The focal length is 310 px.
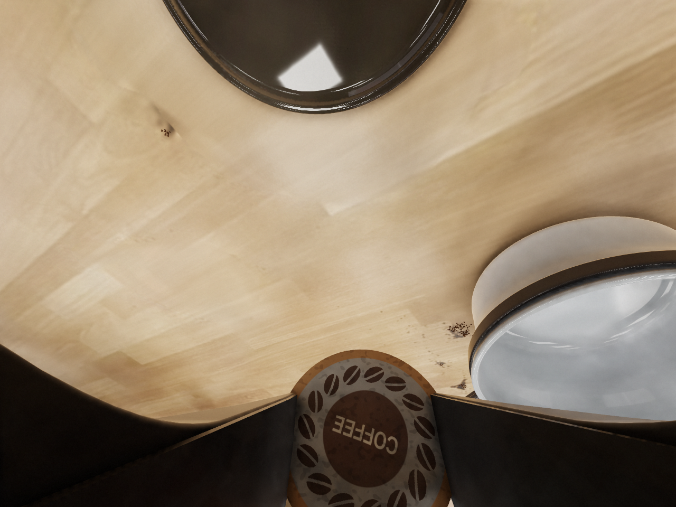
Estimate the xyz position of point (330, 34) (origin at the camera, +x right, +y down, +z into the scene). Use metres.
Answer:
(-0.003, -0.081, 0.113)

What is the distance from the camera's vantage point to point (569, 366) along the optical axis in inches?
7.71

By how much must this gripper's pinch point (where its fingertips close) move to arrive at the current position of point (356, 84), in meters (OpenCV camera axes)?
(0.001, -0.117, 0.025)

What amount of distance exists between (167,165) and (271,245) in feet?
0.24

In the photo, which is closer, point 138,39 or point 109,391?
point 138,39

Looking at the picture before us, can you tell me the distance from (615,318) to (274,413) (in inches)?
8.61

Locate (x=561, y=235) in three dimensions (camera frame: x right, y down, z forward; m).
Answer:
(0.104, -0.009, 0.143)

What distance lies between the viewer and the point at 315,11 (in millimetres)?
109

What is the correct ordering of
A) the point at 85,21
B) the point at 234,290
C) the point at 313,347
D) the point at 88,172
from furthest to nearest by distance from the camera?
the point at 313,347 → the point at 234,290 → the point at 88,172 → the point at 85,21

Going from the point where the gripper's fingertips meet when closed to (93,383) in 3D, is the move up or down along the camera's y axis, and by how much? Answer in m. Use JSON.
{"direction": "down", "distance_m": 0.110}

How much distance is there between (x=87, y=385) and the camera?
0.38m

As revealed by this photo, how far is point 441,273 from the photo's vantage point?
18.8 centimetres

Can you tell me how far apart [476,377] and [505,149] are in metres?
0.11

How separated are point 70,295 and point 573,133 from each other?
1.214ft

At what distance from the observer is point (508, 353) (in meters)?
0.20

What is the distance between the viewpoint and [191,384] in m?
0.34

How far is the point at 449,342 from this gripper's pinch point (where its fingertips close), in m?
0.15

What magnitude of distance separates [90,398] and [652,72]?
0.18 metres

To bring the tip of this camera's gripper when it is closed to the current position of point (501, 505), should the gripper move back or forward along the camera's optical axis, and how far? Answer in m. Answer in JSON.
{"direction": "back", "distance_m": 0.042}

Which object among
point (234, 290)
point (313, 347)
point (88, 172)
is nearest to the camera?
point (88, 172)

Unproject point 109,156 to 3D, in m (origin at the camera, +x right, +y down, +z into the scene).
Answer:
(-0.130, -0.055, 0.174)

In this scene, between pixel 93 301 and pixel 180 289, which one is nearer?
pixel 180 289

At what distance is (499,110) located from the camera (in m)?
0.13

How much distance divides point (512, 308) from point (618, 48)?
0.341ft

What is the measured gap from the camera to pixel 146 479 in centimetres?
2.4

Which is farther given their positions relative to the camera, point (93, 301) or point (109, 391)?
point (109, 391)

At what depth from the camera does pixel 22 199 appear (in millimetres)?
205
